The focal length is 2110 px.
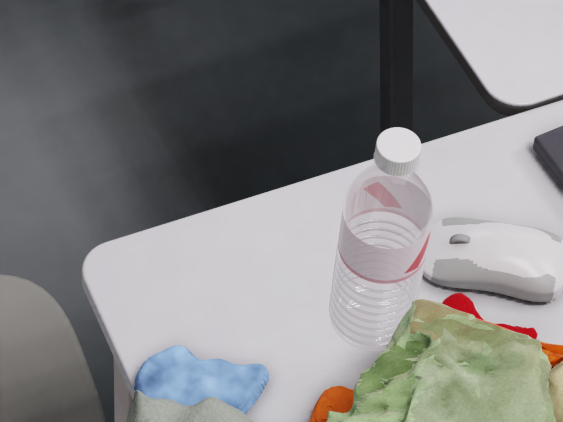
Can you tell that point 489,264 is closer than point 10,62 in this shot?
Yes

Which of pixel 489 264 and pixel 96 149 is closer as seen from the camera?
pixel 489 264

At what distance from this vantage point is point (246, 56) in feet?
8.968

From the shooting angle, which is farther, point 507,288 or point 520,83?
point 520,83

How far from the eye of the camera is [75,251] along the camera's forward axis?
253.5 centimetres

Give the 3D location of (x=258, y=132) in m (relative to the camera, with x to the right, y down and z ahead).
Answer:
(-0.029, -0.099, 2.659)

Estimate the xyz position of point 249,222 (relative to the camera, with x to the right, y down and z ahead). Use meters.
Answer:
(-0.025, 0.009, 1.651)

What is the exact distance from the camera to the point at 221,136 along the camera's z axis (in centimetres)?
265.2

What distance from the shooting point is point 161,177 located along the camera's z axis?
260.9 centimetres

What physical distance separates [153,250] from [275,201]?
10.8cm

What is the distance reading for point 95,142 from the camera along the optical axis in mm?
2636

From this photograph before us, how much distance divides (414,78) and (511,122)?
3.300 ft

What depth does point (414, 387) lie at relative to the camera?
56.51 inches

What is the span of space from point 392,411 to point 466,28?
0.467m

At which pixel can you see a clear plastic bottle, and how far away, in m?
(364, 252), 1.484 m

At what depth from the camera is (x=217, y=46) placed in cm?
274.1

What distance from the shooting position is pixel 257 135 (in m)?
2.657

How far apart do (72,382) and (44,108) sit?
2.700 feet
